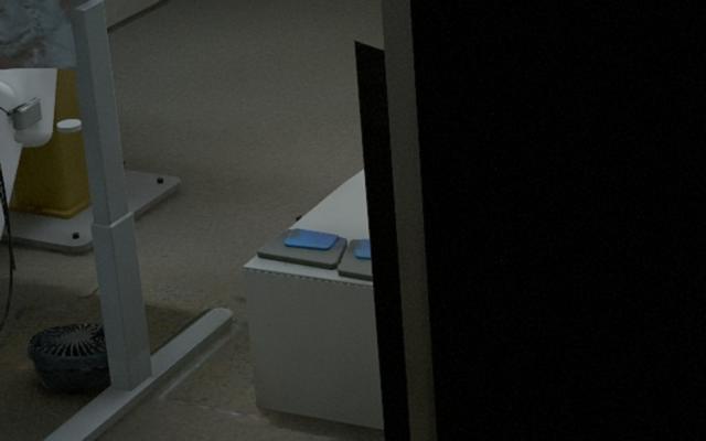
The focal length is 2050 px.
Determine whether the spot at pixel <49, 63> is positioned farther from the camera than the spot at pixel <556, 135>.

Yes.

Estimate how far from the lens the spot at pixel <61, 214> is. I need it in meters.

4.89 m.

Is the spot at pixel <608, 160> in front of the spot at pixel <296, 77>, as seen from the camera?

Yes.

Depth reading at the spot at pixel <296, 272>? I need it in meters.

3.85 m.

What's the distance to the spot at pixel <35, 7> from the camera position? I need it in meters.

3.47 m.

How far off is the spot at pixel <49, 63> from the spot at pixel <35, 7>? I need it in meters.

0.10 m.

